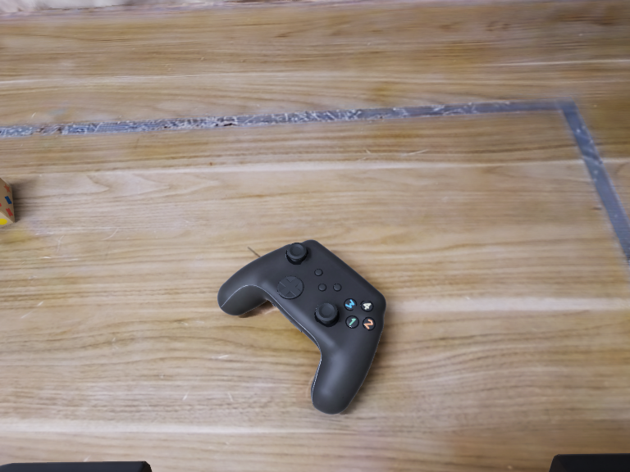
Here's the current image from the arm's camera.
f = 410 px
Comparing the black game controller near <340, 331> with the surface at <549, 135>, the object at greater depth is the surface at <549, 135>.
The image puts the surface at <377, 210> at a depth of 45 cm.
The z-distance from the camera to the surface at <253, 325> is 39 cm.
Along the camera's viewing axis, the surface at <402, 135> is 51 cm out.
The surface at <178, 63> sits 60 cm from the camera.
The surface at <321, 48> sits 60 cm from the camera.
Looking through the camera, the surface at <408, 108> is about 53 cm away.
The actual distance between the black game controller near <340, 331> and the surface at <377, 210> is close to 16 cm.
